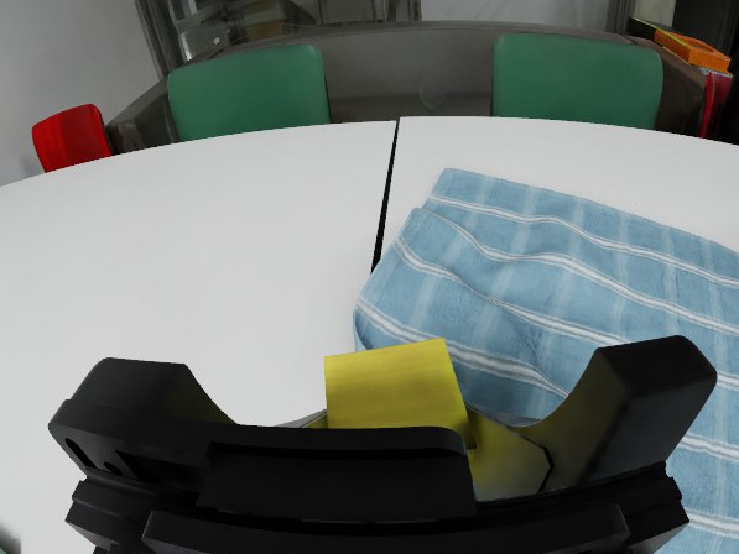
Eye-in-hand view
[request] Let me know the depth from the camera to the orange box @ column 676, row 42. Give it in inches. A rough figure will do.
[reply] It's about 39 in away.
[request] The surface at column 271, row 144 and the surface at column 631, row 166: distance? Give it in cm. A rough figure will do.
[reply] Straight line: 48 cm.
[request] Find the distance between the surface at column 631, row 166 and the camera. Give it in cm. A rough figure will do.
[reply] Roughly 38 cm.
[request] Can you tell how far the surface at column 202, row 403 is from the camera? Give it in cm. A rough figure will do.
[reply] Estimated at 6 cm.
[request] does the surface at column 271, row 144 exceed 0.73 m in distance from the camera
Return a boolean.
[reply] false
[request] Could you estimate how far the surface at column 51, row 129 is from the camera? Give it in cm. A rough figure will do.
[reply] It's about 95 cm away.
